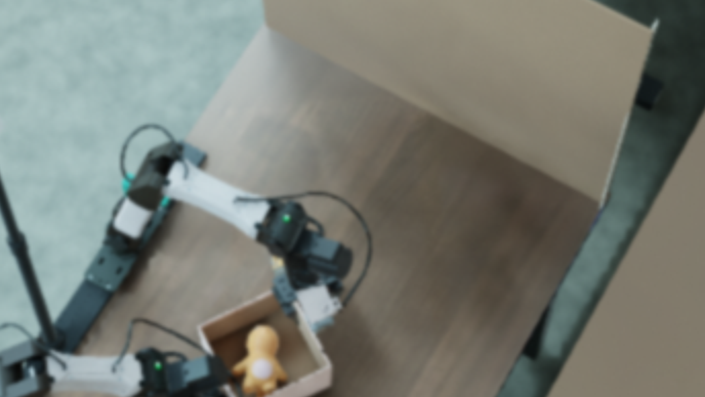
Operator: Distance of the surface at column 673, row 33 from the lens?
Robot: 4.73 metres
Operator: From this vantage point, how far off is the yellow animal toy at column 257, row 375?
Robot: 3.48 metres
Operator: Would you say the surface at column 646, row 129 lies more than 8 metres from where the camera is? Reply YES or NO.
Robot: NO
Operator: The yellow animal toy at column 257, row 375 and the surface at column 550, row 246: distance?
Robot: 0.63 metres
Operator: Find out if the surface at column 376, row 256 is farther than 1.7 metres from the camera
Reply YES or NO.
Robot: YES
